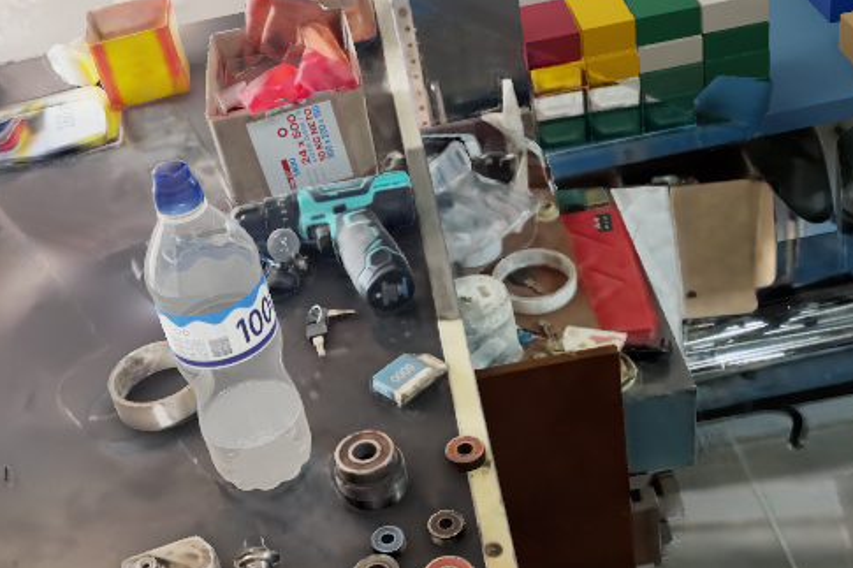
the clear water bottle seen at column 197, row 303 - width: 0.08 metres
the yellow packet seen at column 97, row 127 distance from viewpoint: 1.48 metres
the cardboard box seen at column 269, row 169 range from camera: 1.26 metres
